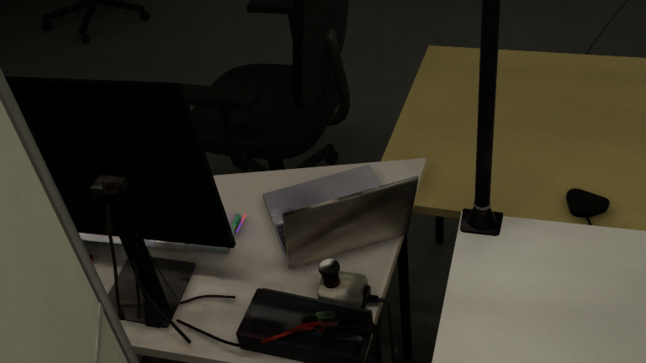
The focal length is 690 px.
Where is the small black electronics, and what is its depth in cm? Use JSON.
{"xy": [585, 208], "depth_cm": 141.9}
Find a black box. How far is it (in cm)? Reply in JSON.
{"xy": [283, 318], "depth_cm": 122.1}
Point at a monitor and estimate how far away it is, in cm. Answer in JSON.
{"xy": [123, 131], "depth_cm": 109.9}
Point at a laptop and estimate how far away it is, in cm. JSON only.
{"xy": [356, 222], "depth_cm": 129.6}
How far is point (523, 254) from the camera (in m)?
1.288
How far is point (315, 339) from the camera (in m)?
1.180
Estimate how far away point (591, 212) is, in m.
1.414
